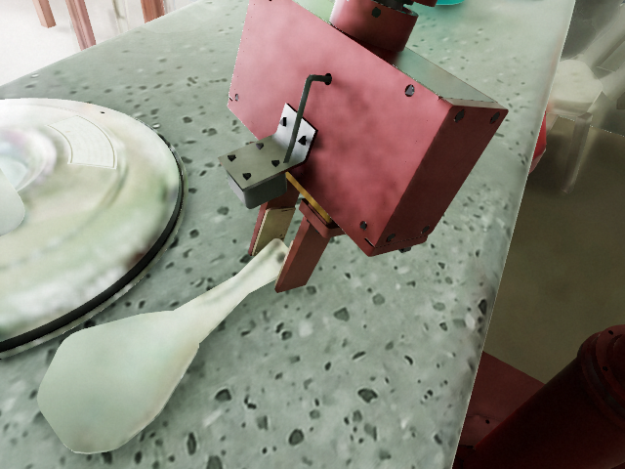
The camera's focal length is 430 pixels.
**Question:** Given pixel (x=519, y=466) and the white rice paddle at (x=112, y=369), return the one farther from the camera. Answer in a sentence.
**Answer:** Pixel (x=519, y=466) is the more distant one.

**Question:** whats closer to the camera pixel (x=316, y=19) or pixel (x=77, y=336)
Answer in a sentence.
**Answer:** Pixel (x=316, y=19) is closer.

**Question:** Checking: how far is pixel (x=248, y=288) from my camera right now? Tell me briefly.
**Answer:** 10.3 inches from the camera.

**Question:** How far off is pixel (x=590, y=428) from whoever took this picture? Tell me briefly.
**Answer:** 21.6 inches or so.

